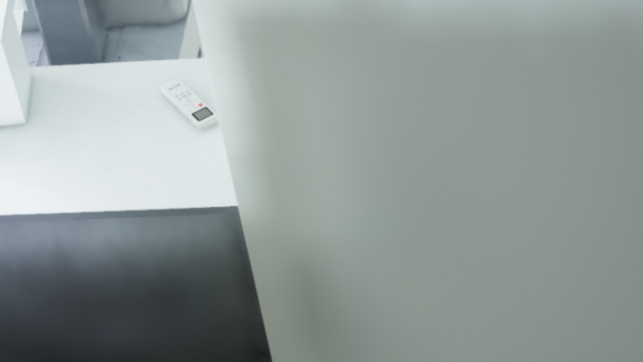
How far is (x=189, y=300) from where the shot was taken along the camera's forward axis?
13.168 feet

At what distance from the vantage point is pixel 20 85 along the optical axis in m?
4.087

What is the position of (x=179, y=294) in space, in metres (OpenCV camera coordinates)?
(-0.281, 0.225, 4.005)

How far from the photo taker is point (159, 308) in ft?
13.245

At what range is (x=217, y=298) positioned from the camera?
4.003 metres

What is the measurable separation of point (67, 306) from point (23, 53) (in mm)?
533

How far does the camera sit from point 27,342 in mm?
4138

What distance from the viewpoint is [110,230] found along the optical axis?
3.905 metres

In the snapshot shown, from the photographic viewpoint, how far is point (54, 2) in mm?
4634

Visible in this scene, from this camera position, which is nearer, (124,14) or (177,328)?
(177,328)

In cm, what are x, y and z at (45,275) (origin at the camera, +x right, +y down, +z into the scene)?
(-54.7, 18.7, 400.3)

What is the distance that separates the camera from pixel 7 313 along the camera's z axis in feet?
13.408

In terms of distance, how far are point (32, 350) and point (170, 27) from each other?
3.316 feet

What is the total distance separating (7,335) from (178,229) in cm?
49.3

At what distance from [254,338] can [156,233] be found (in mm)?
329

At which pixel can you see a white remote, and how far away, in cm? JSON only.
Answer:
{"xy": [189, 105], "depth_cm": 404.0}

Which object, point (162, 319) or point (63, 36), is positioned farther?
point (63, 36)
